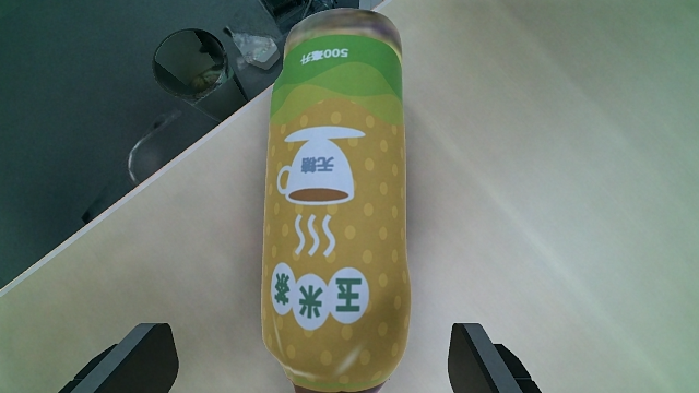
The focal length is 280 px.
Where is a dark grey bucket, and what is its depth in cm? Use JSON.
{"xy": [194, 76], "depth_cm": 80.6}
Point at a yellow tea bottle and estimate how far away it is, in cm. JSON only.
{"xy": [324, 242], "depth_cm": 10.6}
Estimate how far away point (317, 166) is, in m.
0.111
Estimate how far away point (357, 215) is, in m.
0.108
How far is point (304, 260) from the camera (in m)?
0.107
